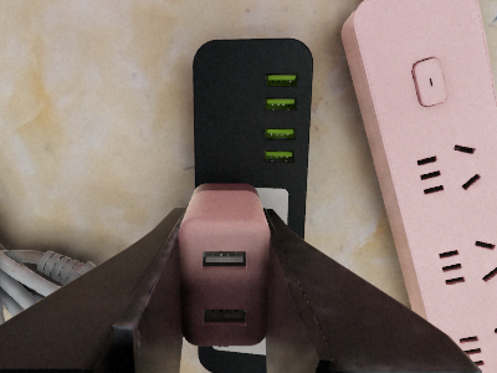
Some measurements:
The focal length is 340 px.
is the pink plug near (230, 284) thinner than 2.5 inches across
Yes
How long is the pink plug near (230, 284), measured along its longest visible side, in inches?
2.1
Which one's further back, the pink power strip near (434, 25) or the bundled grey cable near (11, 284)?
bundled grey cable
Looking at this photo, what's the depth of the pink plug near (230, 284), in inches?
3.8
